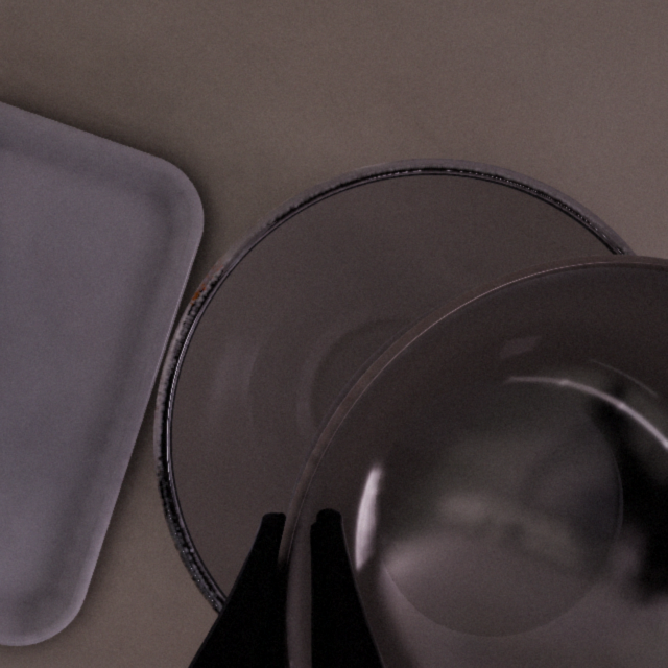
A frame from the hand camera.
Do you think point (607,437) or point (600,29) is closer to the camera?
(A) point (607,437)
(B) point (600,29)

(A)

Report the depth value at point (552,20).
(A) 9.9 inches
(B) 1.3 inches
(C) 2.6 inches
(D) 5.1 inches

(A)

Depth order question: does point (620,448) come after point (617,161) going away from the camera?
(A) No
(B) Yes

(A)

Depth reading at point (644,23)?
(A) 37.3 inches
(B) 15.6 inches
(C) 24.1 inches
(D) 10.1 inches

(D)

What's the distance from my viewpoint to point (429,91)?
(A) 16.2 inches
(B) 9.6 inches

(B)

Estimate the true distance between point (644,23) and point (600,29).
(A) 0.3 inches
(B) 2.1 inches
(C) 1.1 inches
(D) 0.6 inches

(C)

